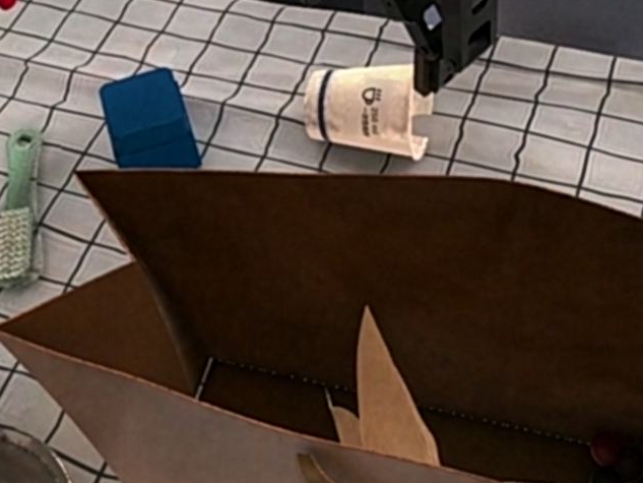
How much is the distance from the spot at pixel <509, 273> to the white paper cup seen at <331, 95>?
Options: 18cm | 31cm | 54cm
31cm
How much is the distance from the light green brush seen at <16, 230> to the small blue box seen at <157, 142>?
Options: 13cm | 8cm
13cm
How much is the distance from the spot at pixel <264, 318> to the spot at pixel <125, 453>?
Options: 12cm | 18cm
12cm
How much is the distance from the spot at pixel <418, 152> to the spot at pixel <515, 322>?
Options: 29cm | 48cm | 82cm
29cm
